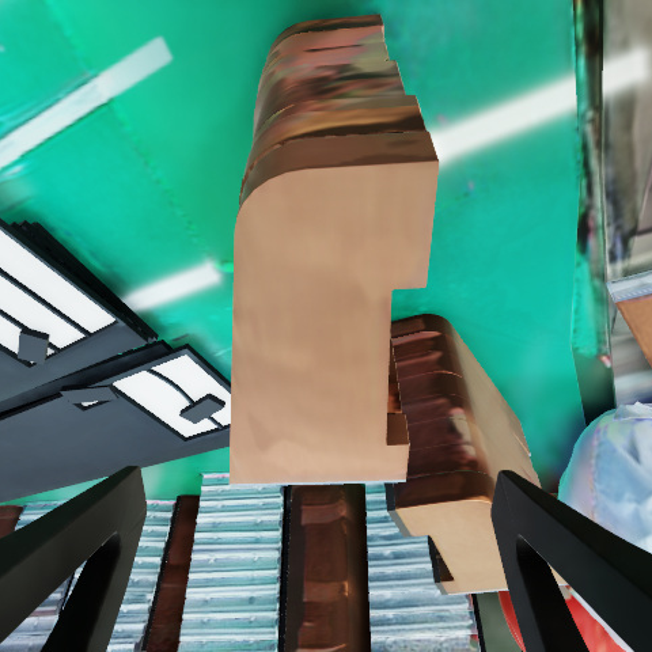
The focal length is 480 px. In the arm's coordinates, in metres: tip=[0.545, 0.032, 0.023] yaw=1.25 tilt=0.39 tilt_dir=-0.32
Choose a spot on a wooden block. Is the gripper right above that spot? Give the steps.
Wooden block: at (291, 416)
Where the gripper would land: (321, 341)
Gap right in the picture ≈ -0.010 m
Gap up in the picture ≈ -0.041 m
Picture right, in the arm's axes = (cos(yaw), sin(yaw)) = (cos(1.25), sin(1.25)) = (0.315, 0.949)
Picture up, in the arm's axes = (-sin(yaw), cos(yaw)) = (-0.949, 0.315)
Move = gap right * picture right + gap up * picture up = -0.010 * (0.315, 0.949) + (-0.041) * (-0.949, 0.315) = (0.036, -0.022) m
New position = tip + move = (0.545, 0.032) + (0.036, -0.022) = (0.581, 0.010) m
Length of the move = sqrt(0.036^2 + (-0.022)^2) = 0.042 m
Lined up (within 0.02 m)? 0.042 >= 0.02, so no
